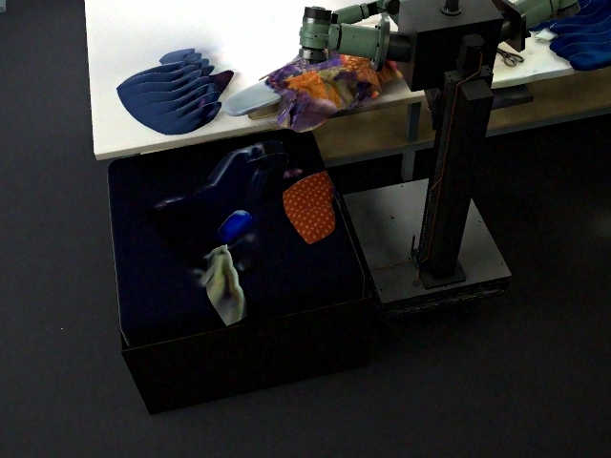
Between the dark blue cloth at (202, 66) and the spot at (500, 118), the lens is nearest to the dark blue cloth at (202, 66).
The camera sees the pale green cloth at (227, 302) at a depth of 2.4 m.
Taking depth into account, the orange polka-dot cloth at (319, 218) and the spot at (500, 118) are 1.3 m apart.
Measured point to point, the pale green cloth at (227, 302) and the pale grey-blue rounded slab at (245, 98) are 0.8 m apart.
